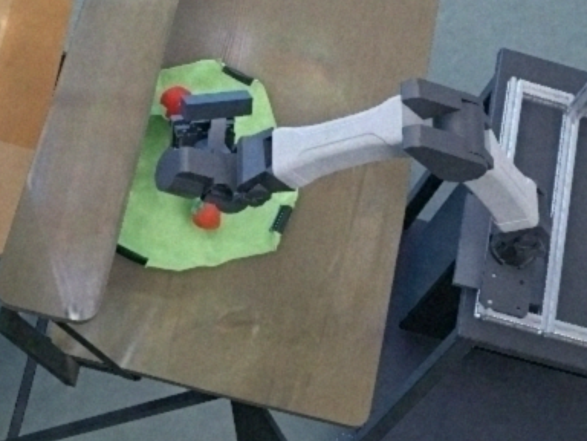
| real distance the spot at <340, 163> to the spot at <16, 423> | 1.0 meters |
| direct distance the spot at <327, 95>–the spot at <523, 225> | 0.4 meters |
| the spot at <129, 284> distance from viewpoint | 2.3 meters |
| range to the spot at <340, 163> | 2.1 meters |
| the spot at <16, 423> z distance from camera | 2.8 meters |
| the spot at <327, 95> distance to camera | 2.5 meters |
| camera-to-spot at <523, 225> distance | 2.2 meters |
